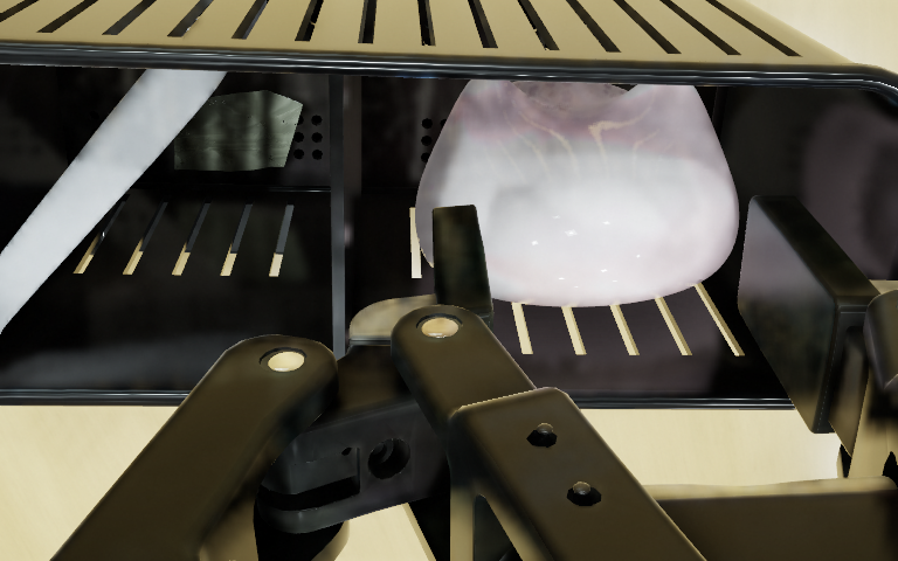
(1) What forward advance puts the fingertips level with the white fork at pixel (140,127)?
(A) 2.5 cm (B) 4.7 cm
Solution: B
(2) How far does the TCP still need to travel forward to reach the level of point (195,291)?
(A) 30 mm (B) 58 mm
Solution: A
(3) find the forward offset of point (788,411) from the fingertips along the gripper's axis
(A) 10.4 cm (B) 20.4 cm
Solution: A
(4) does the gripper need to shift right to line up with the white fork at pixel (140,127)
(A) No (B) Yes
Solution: A
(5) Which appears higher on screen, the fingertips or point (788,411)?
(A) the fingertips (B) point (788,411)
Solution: A
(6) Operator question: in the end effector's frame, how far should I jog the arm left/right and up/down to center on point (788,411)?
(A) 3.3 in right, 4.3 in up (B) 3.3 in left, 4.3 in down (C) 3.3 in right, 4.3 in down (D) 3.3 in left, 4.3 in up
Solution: C
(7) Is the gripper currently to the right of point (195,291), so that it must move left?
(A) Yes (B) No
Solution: A
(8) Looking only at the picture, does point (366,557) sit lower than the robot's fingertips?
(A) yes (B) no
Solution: A
